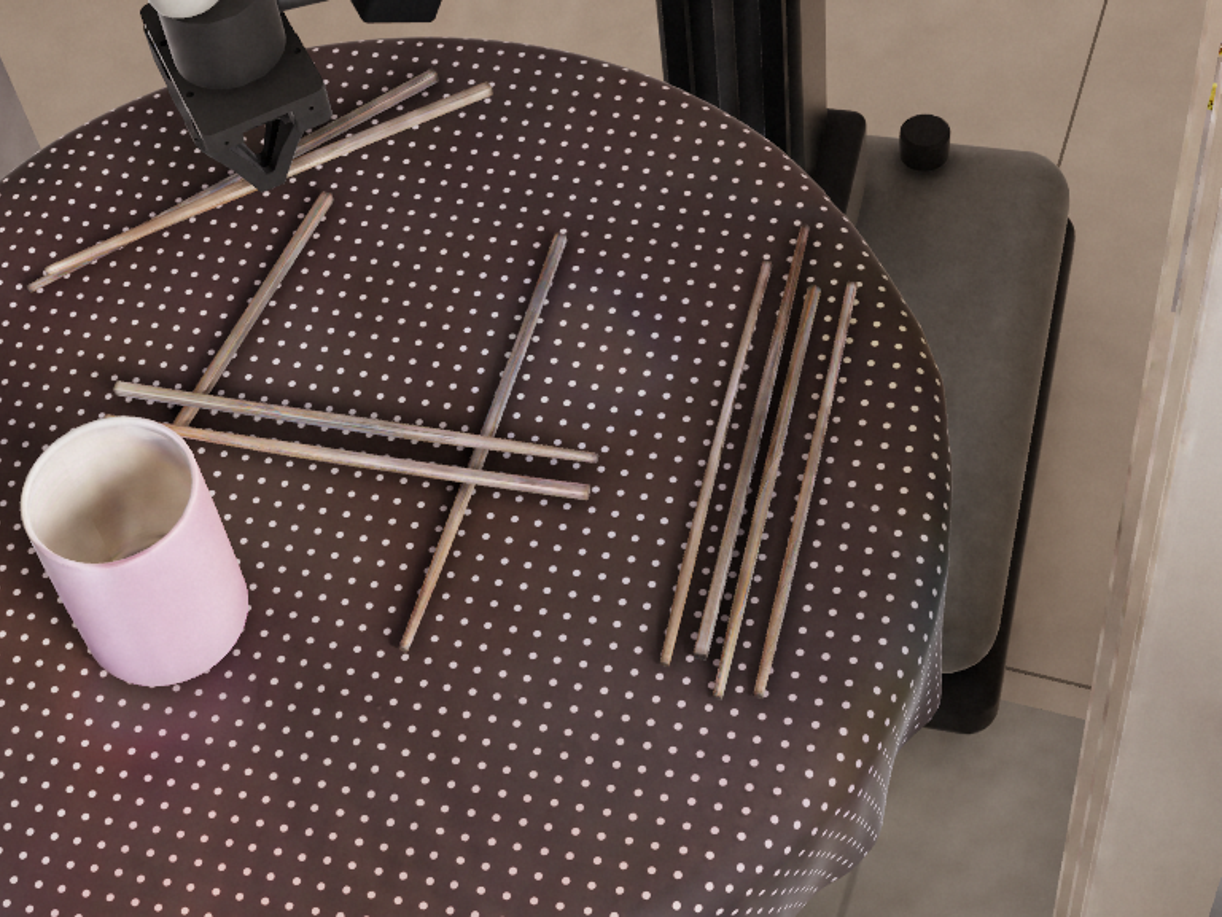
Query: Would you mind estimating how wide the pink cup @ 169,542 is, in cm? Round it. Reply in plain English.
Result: The breadth of the pink cup @ 169,542 is about 8 centimeters.
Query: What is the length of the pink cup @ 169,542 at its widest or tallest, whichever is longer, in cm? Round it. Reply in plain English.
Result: The longest visible dimension of the pink cup @ 169,542 is 13 centimeters.
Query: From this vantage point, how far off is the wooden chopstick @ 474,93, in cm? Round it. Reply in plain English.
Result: Looking through the camera, the wooden chopstick @ 474,93 is about 123 centimeters away.
